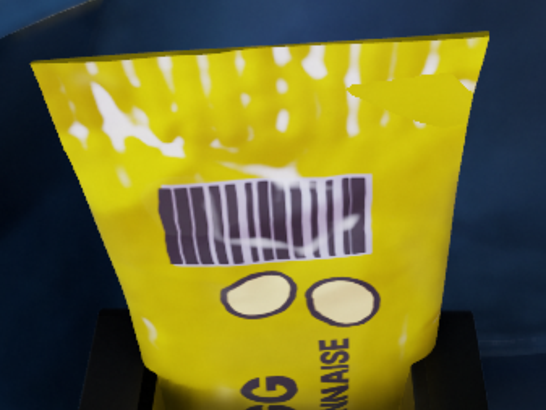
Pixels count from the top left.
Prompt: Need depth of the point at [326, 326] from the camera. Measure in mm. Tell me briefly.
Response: 88 millimetres, roughly.

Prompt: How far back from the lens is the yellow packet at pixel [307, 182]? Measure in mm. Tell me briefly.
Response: 74 millimetres.

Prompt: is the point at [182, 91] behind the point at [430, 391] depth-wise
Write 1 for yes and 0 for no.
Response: 0

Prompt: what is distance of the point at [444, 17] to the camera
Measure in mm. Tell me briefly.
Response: Depth: 125 millimetres.

